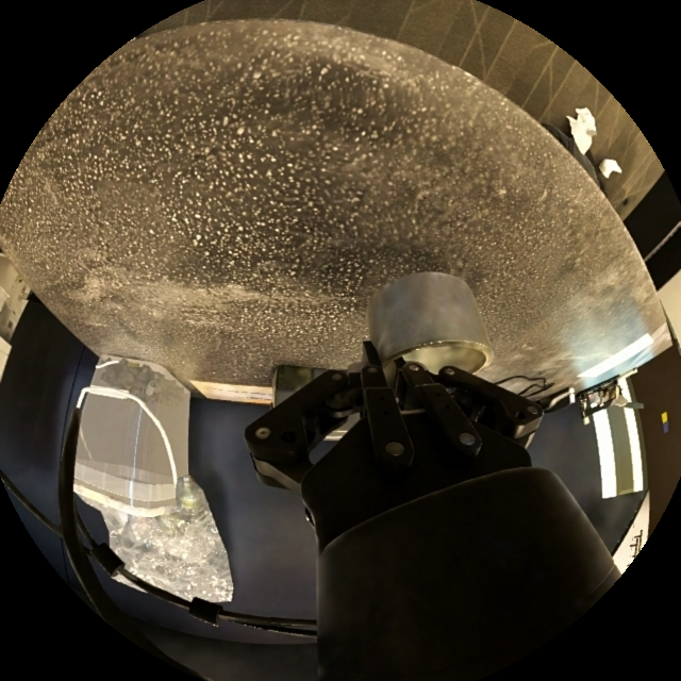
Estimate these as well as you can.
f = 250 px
Checking pixel (x=464, y=579) against pixel (x=325, y=484), the one with less depth is pixel (x=464, y=579).
From where the picture was taken, pixel (x=614, y=266) is about 155 mm away.
From the lens, pixel (x=262, y=326) is about 261 mm away.
Of pixel (x=424, y=416) and pixel (x=115, y=256), the one farther from the camera is pixel (x=115, y=256).
